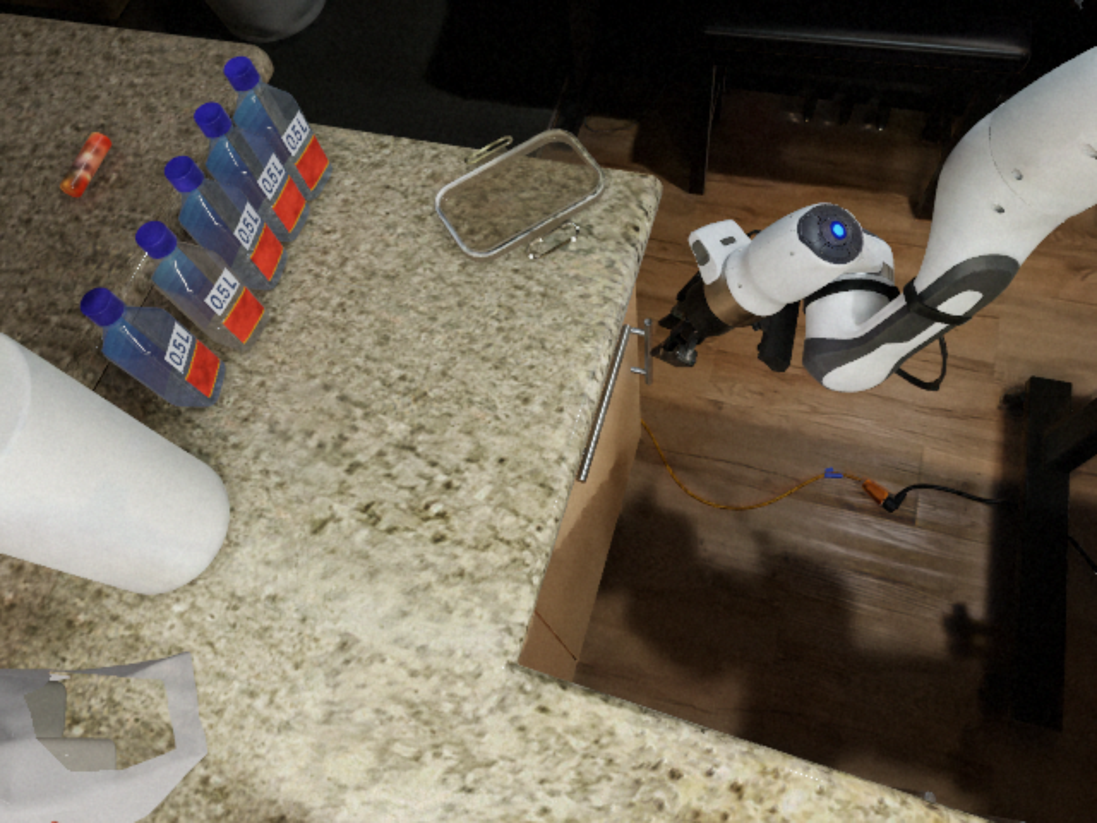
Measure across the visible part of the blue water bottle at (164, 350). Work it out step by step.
Actual size ≈ 7.2 cm
Endpoints: (142, 382), (183, 325)
Size in pixels = sqrt((183 - 142)^2 + (382 - 325)^2) = 70 px
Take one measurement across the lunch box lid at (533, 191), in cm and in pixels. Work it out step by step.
Actual size ≈ 18.8 cm
Endpoints: (451, 236), (592, 159)
Size in pixels = sqrt((592 - 451)^2 + (236 - 159)^2) = 161 px
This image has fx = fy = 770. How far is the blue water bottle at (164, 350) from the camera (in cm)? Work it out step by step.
Depth = focal length * actual size / size in pixels = 770 * 7.2 / 70 = 79.2 cm
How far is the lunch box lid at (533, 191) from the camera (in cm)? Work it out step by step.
Depth = focal length * actual size / size in pixels = 770 * 18.8 / 161 = 89.9 cm
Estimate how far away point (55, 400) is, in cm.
55.8
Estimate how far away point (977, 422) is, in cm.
159.7
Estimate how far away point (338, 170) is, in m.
0.955
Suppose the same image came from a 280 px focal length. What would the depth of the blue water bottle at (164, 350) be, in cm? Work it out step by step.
Depth = focal length * actual size / size in pixels = 280 * 7.2 / 70 = 28.8 cm
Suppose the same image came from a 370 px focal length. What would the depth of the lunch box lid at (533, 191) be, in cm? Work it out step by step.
Depth = focal length * actual size / size in pixels = 370 * 18.8 / 161 = 43.2 cm
